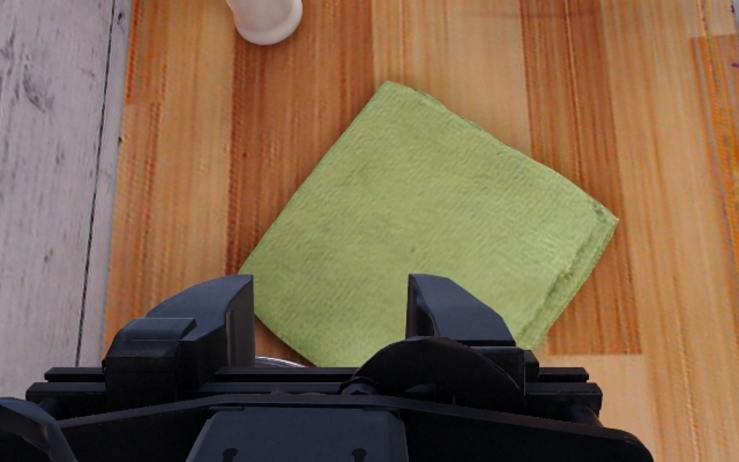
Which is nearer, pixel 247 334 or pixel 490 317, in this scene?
pixel 490 317

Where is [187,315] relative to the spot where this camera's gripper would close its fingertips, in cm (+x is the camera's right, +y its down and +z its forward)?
(-2.6, -0.5, -3.3)

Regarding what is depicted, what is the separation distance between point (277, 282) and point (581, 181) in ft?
0.39

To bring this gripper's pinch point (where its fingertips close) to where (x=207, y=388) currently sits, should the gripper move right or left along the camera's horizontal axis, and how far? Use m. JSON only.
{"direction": "left", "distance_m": 0.019}

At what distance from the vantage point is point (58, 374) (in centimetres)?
11.2

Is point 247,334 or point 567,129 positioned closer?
point 247,334

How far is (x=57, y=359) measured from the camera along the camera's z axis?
21.5cm

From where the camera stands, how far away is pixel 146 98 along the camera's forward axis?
0.869 feet

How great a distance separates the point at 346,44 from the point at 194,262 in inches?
4.32

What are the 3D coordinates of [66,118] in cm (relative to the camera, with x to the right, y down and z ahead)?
(-11.2, -4.2, 22.7)

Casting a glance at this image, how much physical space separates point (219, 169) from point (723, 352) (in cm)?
19.8

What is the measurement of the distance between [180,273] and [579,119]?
0.546 feet

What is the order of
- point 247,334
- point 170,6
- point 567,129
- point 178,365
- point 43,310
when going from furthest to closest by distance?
point 170,6
point 567,129
point 43,310
point 247,334
point 178,365

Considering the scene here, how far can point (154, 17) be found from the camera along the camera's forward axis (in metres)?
0.27

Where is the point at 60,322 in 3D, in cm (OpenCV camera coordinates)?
(-11.0, 3.3, 21.8)

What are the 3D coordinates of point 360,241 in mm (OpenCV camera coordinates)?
(-3, 4, 228)

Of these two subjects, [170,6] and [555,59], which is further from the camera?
[170,6]

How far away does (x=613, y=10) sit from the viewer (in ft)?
0.79

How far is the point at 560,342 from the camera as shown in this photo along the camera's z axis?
0.21m

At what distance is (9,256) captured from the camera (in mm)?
195

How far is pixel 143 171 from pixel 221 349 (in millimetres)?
164

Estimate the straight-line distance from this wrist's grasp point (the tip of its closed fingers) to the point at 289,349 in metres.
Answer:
0.08

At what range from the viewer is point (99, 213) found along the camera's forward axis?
245mm

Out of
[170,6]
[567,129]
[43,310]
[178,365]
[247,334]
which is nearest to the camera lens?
[178,365]

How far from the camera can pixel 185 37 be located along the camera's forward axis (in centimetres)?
26.9

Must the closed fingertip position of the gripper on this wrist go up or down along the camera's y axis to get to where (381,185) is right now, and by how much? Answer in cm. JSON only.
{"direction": "up", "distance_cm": 3.9}
